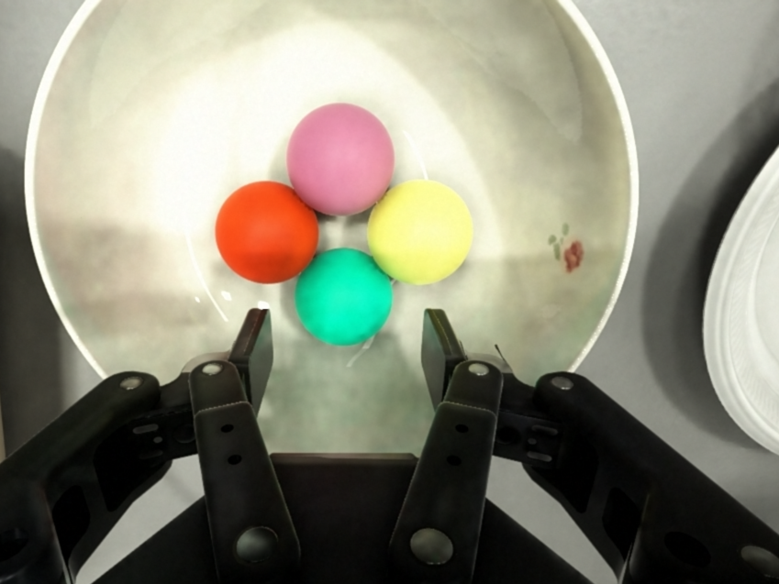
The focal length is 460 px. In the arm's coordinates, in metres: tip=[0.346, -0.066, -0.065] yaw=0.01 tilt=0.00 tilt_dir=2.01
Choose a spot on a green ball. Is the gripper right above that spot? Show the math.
Green ball: at (350, 301)
Spot straight below the gripper: (346, 320)
Offset right in the image ≈ 0.002 m
Offset up in the image ≈ 0.008 m
Image right, in the arm's axes = (cos(yaw), sin(yaw)) = (cos(0.01), sin(0.01)) = (1.000, 0.010)
Image up, in the arm's axes = (-sin(yaw), cos(yaw)) = (-0.010, 1.000)
Move = offset right × image right + offset up × image up = 0.002 × (1.000, 0.010) + 0.008 × (-0.010, 1.000) = (0.002, 0.008) m
Goal = tip + move = (0.346, -0.066) + (0.002, 0.008) = (0.348, -0.058) m
Distance to move = √(0.002² + 0.008²) = 0.008 m
Lined up (within 0.02 m)? 0.008 < 0.02, so yes
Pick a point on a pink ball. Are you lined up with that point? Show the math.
Pink ball: at (330, 147)
Spot straight below the gripper: (346, 320)
Offset right in the image ≈ -0.004 m
Offset up in the image ≈ 0.062 m
Image right, in the arm's axes = (cos(yaw), sin(yaw)) = (cos(0.01), sin(0.01)) = (1.000, 0.010)
Image up, in the arm's axes = (-sin(yaw), cos(yaw)) = (-0.010, 1.000)
Move = offset right × image right + offset up × image up = -0.004 × (1.000, 0.010) + 0.062 × (-0.010, 1.000) = (-0.005, 0.062) m
Goal = tip + move = (0.346, -0.066) + (-0.005, 0.062) = (0.341, -0.004) m
Distance to move = √((-0.005)² + 0.062²) = 0.062 m
Lined up (within 0.02 m)? 0.062 ≥ 0.02, so no
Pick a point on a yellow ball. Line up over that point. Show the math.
Yellow ball: at (428, 241)
Spot straight below the gripper: (346, 320)
Offset right in the image ≈ 0.028 m
Offset up in the image ≈ 0.031 m
Image right, in the arm's axes = (cos(yaw), sin(yaw)) = (cos(0.01), sin(0.01)) = (1.000, 0.010)
Image up, in the arm's axes = (-sin(yaw), cos(yaw)) = (-0.010, 1.000)
Move = offset right × image right + offset up × image up = 0.028 × (1.000, 0.010) + 0.031 × (-0.010, 1.000) = (0.028, 0.031) m
Goal = tip + move = (0.346, -0.066) + (0.028, 0.031) = (0.374, -0.035) m
Distance to move = √(0.028² + 0.031²) = 0.042 m
Lined up to begin with (within 0.02 m)? 0.042 ≥ 0.02, so no
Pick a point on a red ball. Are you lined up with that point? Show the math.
Red ball: at (258, 226)
Spot straight below the gripper: (346, 320)
Offset right in the image ≈ -0.031 m
Offset up in the image ≈ 0.035 m
Image right, in the arm's axes = (cos(yaw), sin(yaw)) = (cos(0.01), sin(0.01)) = (1.000, 0.010)
Image up, in the arm's axes = (-sin(yaw), cos(yaw)) = (-0.010, 1.000)
Move = offset right × image right + offset up × image up = -0.031 × (1.000, 0.010) + 0.035 × (-0.010, 1.000) = (-0.031, 0.035) m
Goal = tip + move = (0.346, -0.066) + (-0.031, 0.035) = (0.315, -0.031) m
Distance to move = √((-0.031)² + 0.035²) = 0.047 m
Lined up (within 0.02 m)? 0.047 ≥ 0.02, so no
